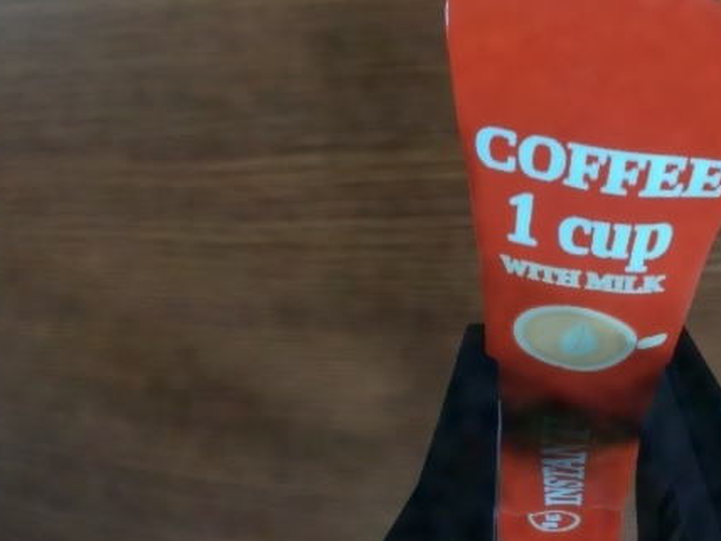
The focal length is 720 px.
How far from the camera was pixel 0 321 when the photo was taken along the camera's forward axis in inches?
7.52

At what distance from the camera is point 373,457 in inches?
8.24

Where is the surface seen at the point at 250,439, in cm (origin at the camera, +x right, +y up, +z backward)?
(-3.4, -5.1, -21.3)

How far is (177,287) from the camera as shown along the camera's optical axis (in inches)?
6.40

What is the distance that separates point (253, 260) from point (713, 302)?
98 millimetres

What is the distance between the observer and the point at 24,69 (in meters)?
0.123

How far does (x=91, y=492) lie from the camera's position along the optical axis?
0.279 meters

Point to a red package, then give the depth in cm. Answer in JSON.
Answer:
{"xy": [615, 96], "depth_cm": 6.3}

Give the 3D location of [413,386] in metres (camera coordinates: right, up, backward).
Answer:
(0.013, -0.029, -0.177)

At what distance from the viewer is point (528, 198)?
0.246 ft

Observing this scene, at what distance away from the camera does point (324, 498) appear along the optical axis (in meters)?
0.238

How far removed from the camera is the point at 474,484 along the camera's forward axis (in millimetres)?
82

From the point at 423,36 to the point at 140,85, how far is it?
0.171 feet

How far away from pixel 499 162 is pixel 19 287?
14.8 cm
